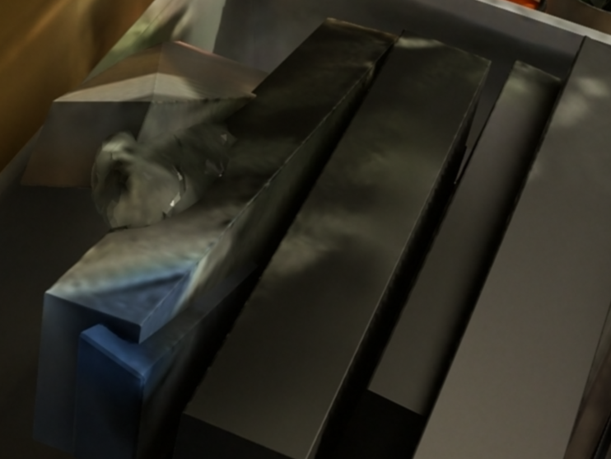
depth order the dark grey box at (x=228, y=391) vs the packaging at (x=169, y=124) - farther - the packaging
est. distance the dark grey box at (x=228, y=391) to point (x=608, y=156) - 20.4 centimeters
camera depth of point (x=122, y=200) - 49.8 centimeters
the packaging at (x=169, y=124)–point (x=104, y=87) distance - 4.5 centimeters
